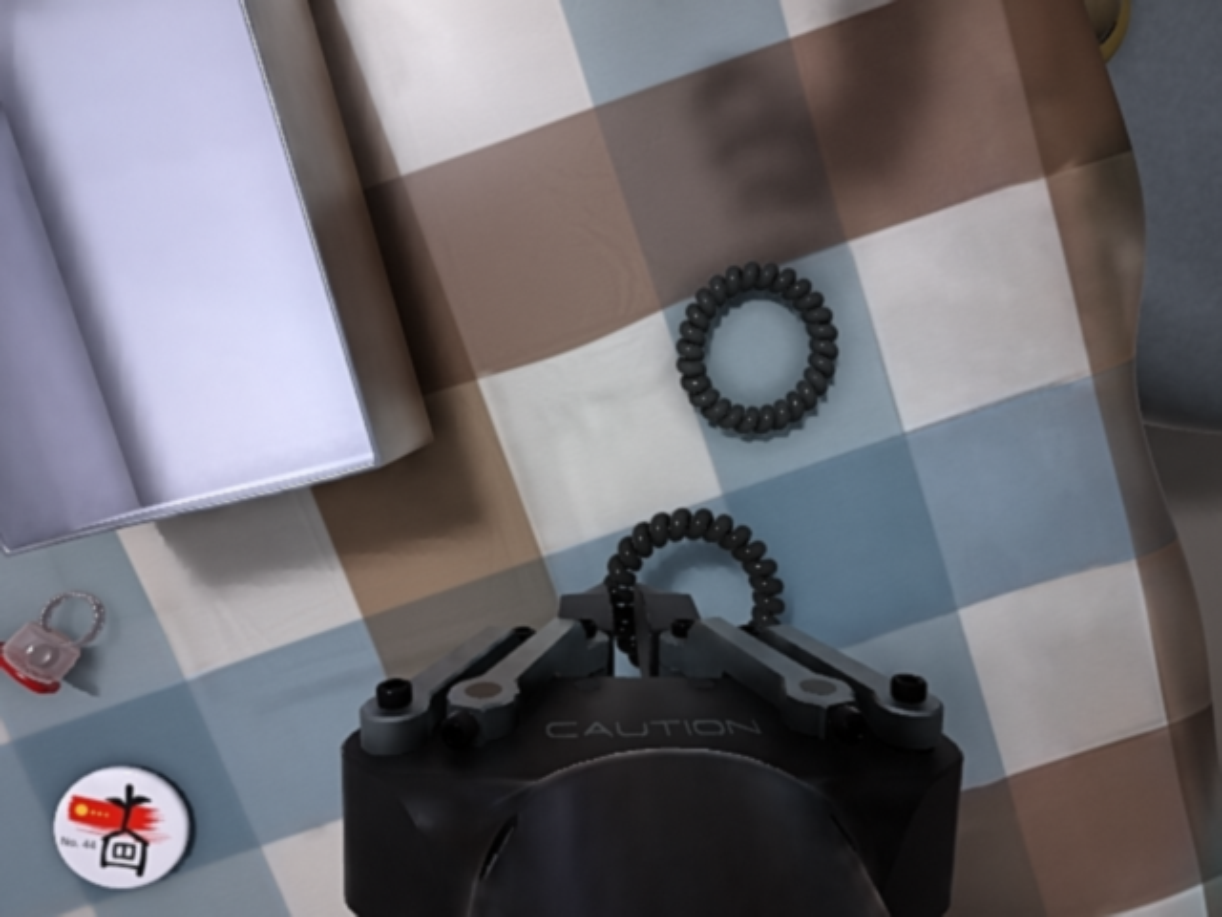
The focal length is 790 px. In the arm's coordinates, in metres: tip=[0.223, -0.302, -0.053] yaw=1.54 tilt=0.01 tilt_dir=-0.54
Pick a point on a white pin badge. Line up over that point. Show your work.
White pin badge: at (100, 833)
Spot straight below the gripper: (615, 561)
Gap right in the image ≈ -0.175 m
Gap up in the image ≈ -0.093 m
Image right, in the arm's axes = (cos(yaw), sin(yaw)) = (cos(1.54), sin(1.54)) = (0.031, 1.000)
Image up, in the arm's axes = (-sin(yaw), cos(yaw)) = (-1.000, 0.031)
Move = gap right × image right + gap up × image up = -0.175 × (0.031, 1.000) + (-0.093) × (-1.000, 0.031) = (0.088, -0.178) m
Goal = tip + move = (0.223, -0.302) + (0.088, -0.178) = (0.311, -0.480) m
Length of the move = √(0.088² + (-0.178)²) = 0.199 m
Lined up before moving (within 0.02 m)? 0.199 ≥ 0.02, so no
